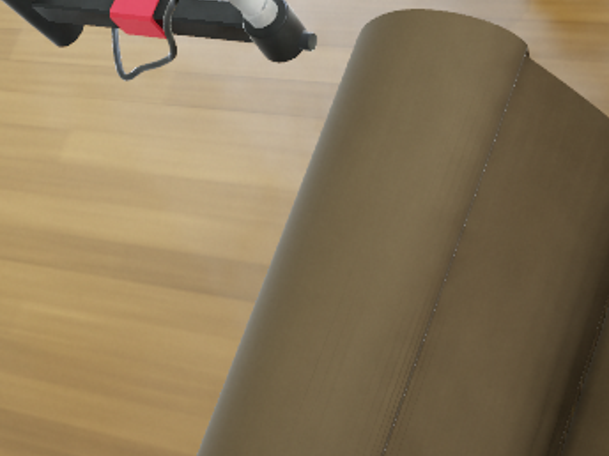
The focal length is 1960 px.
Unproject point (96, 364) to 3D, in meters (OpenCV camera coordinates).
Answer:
(-0.297, 0.196, 2.796)

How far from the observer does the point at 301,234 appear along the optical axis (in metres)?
1.772

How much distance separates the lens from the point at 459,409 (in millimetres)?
1757

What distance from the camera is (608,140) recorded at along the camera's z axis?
188.3 centimetres

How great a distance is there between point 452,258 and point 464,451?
174 millimetres

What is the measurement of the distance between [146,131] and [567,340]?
123.4 centimetres

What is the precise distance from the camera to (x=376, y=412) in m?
1.675

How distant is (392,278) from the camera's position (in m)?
1.704

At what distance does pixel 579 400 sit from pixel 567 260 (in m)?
0.134

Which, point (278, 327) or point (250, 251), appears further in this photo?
point (250, 251)

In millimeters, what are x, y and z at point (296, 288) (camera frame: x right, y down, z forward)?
(-7, 54, 1737)

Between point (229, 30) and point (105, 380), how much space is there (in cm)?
159.5

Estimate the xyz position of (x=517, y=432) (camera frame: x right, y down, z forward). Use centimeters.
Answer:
(19.4, 18.6, 180.5)

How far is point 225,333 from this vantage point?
269.1cm

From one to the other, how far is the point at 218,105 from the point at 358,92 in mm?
1102

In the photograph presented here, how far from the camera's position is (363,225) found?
172.6cm

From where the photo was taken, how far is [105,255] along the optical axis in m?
2.884

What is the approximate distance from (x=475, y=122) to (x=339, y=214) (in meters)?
0.147

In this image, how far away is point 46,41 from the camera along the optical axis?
317.5 cm
